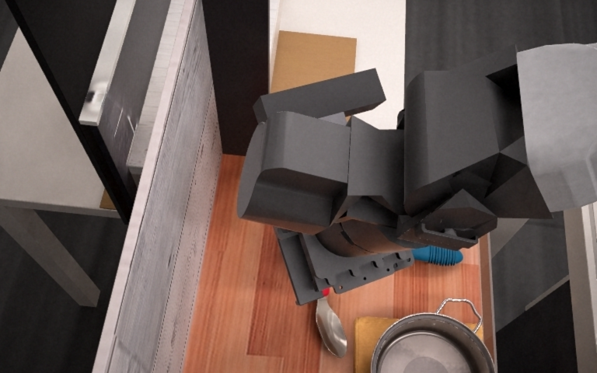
Of the utensil @ (338,347) and point (87,193), the one in front from the camera's view is the utensil @ (338,347).
The camera's distance to point (229,214) comes out to 0.588 m.
Point (331,228) has a depth from the camera of 0.400 m.
Compared with point (137,270), point (337,319) is farther from the lens by 0.212 m.
The camera is separated from point (509,8) by 1.750 m.
